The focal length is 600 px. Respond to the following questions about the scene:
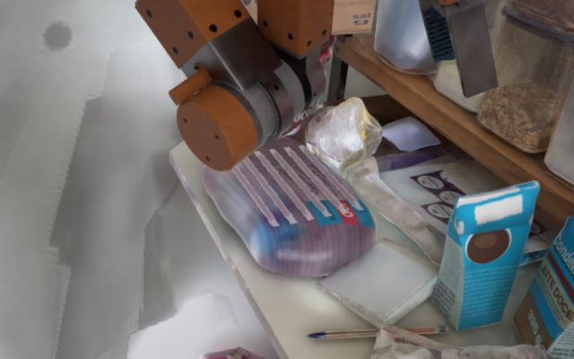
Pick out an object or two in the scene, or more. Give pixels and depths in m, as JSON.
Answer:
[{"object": "blue carton", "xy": [473, 291], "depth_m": 0.615}]

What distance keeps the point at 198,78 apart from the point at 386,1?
49.8 centimetres

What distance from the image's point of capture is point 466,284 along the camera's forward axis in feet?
2.00

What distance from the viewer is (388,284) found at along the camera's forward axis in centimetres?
65.4

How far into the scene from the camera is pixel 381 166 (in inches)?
33.02

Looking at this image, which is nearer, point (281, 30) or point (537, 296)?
point (281, 30)

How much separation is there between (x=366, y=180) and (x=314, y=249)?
0.15 m

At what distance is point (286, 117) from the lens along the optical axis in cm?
47.0

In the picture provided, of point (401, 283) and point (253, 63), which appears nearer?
point (253, 63)

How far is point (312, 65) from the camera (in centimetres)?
48.3

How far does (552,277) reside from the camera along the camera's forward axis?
0.58 meters

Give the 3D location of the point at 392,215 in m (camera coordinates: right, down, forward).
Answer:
(0.127, 0.044, 0.727)

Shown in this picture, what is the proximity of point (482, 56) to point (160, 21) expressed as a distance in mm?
241

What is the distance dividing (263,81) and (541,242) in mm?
419

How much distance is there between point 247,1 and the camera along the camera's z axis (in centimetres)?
74.4

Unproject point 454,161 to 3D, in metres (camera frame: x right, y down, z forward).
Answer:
(0.238, -0.025, 0.860)

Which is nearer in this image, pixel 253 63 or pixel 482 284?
pixel 253 63

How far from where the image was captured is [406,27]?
0.86 m
